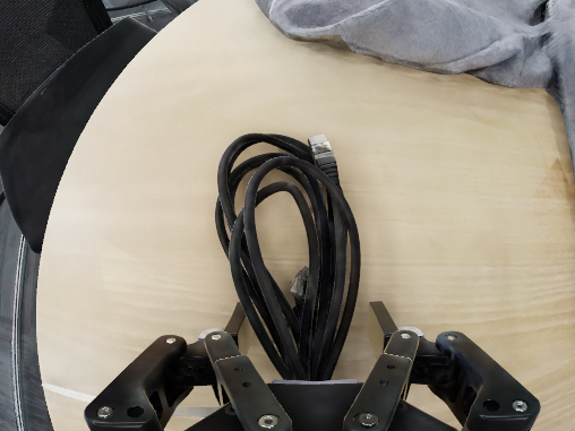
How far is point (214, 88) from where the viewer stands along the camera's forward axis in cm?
22.8

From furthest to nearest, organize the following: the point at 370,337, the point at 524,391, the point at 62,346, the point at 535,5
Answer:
the point at 535,5 > the point at 62,346 > the point at 370,337 > the point at 524,391

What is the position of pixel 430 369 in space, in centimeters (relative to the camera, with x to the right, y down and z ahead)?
(5.8, 6.5, 11.2)

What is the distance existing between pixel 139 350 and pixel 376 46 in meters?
0.27

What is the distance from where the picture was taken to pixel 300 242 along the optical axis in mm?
194

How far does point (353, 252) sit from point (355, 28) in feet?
0.51

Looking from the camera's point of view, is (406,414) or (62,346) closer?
(406,414)

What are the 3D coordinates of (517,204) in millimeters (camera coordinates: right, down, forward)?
(172, -7, 194)

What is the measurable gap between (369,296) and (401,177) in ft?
0.27

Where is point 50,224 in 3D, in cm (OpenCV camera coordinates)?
(-18.9, 0.9, 20.4)

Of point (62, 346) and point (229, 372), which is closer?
point (229, 372)

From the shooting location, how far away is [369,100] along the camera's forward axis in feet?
0.72

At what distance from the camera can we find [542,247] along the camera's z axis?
18.5cm

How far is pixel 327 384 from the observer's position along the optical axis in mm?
96

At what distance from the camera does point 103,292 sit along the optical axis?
18.9 centimetres

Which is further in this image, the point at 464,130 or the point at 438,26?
the point at 464,130

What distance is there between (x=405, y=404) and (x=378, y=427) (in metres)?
0.02

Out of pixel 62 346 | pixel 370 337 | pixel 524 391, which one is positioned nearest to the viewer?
pixel 524 391

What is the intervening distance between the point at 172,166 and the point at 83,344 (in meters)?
0.14

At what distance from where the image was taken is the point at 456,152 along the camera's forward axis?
0.678 ft

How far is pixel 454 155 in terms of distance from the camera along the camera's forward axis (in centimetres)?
20.6

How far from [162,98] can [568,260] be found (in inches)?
13.83

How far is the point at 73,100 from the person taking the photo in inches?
21.04
